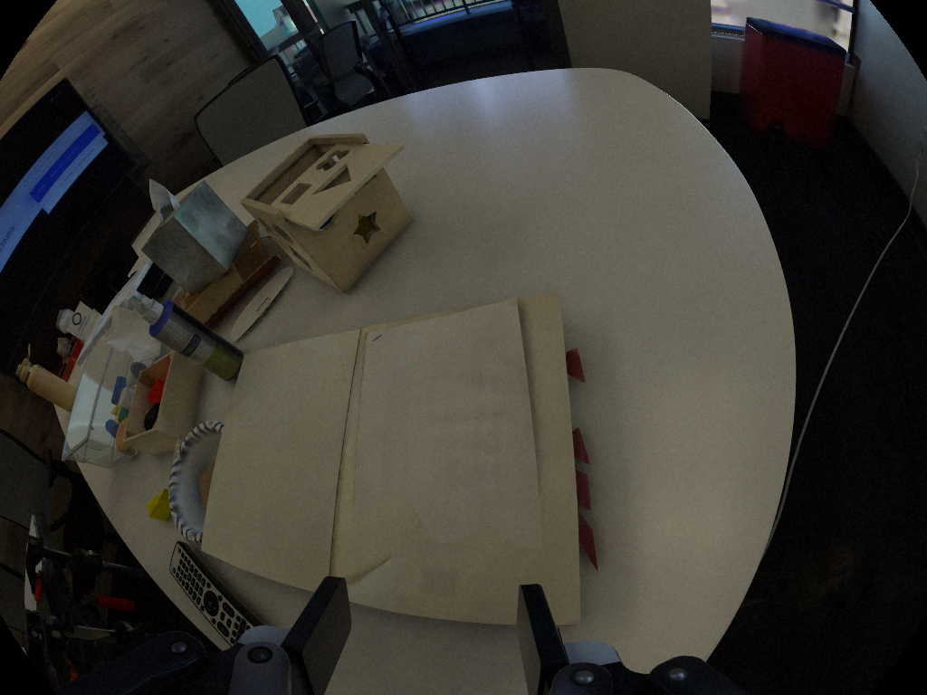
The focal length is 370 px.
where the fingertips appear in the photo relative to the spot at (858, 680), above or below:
above
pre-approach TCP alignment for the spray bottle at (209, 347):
left: 31.3 centimetres, up: 9.8 centimetres
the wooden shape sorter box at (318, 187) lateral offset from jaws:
left: 14.4 centimetres
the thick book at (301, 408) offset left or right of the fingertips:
left: 14.3 centimetres
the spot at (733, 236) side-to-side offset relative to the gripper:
right: 29.4 centimetres
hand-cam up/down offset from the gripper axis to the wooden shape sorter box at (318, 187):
up: 26.2 centimetres
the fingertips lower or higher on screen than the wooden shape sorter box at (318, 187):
lower
